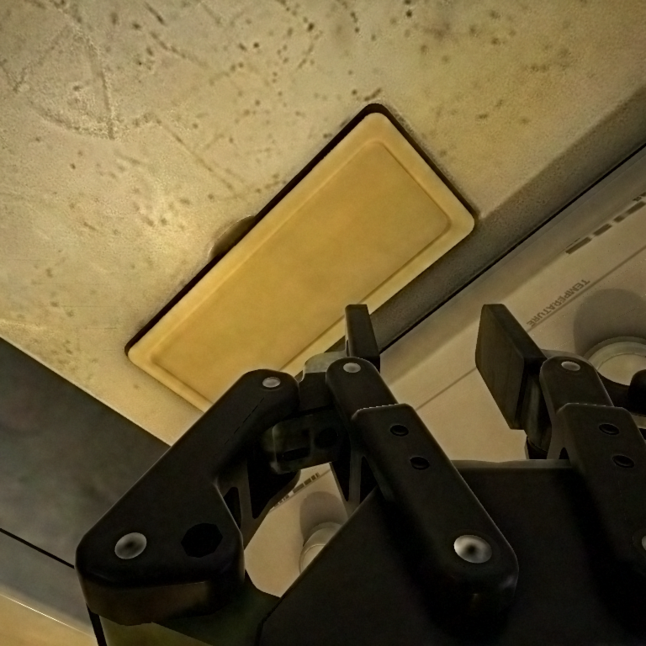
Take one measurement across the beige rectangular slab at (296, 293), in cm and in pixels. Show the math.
Real span ≈ 21.6 cm
Endpoints: (187, 401), (427, 164)
Apparent span = sqrt((427 - 187)^2 + (401 - 164)^2) = 337 px
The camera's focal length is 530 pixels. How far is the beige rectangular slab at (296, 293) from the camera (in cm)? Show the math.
Distance = focal length * real span / apparent span = 530 * 21.6 / 337 = 34.0 cm
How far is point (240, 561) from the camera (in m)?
0.077
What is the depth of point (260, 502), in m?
0.115
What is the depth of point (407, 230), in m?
0.307
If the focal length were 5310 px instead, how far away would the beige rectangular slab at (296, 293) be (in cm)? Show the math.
Distance = focal length * real span / apparent span = 5310 * 21.6 / 337 = 340.3 cm
